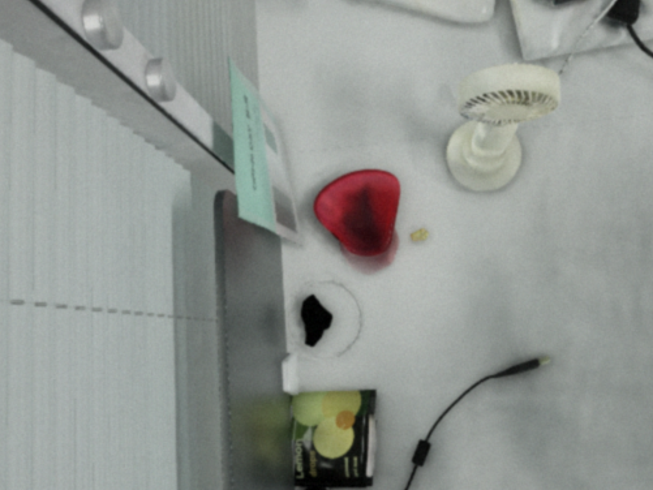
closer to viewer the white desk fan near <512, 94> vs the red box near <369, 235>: the white desk fan
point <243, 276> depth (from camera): 596 mm
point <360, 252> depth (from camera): 755 mm
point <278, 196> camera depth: 736 mm
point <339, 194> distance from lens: 770 mm
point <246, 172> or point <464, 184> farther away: point <464, 184>
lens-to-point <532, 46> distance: 759 mm
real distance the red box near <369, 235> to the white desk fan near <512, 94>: 234 mm
